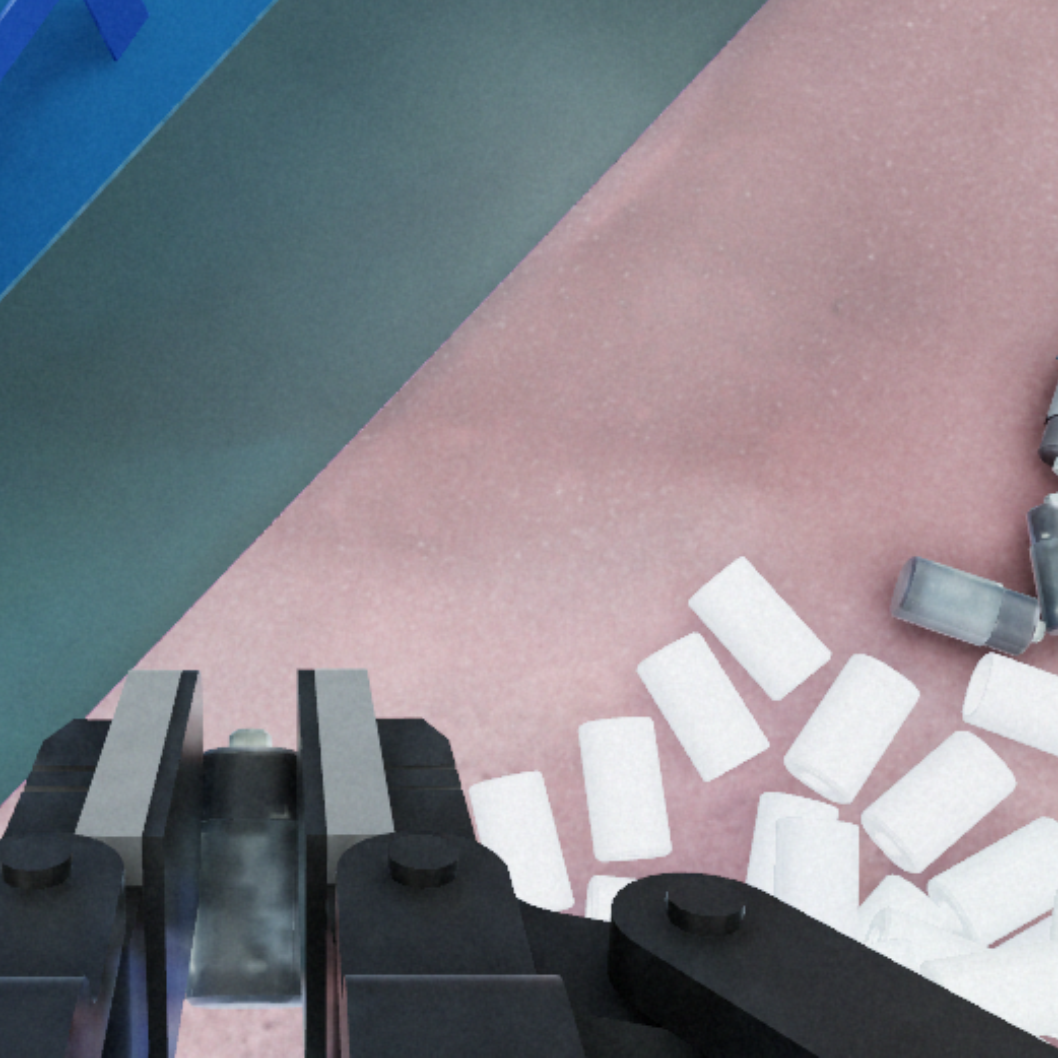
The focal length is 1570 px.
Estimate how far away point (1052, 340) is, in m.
0.317
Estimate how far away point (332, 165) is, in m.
0.341
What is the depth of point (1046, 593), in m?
0.294
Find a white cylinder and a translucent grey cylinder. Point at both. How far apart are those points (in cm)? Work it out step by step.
White cylinder: pixel (622, 756), depth ≈ 28.3 cm
Translucent grey cylinder: pixel (929, 589), depth ≈ 29.2 cm
Gap across the image ≈ 6.6 cm
Depth gap = 29.2 - 28.3 = 0.9 cm
Straight-line distance = √(gap across the image² + depth gap²) = √(6.6² + 0.9²) = 6.7 cm
